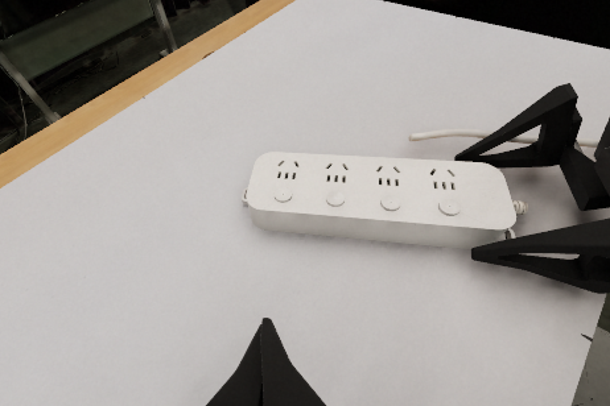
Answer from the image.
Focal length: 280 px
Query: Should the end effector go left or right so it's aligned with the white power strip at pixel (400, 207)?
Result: Right.
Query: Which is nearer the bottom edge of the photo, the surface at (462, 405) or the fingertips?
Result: The surface at (462, 405).
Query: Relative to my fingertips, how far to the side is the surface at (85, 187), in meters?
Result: 0.194 m left.
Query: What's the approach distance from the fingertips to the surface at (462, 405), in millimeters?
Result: 25 mm.
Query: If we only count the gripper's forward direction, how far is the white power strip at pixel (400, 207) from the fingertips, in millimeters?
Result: 120 mm.
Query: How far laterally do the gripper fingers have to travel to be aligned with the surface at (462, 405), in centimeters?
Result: 12.1 cm right.
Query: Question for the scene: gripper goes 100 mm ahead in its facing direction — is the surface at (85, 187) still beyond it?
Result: Yes.
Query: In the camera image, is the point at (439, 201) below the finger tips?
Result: No.
